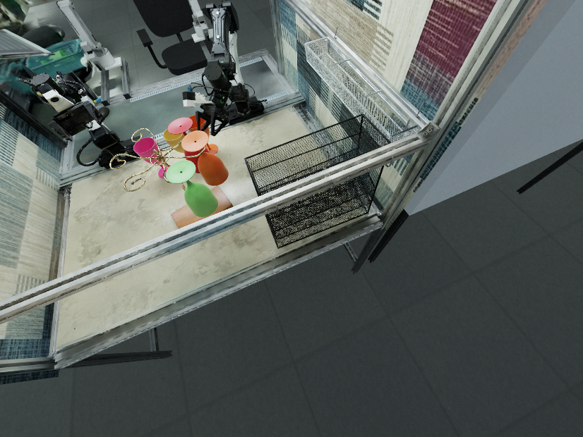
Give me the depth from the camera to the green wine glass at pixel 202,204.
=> 66.3 centimeters
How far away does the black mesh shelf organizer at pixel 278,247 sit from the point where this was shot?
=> 73.6 centimeters
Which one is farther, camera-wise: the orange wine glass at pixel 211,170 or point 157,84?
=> Point 157,84
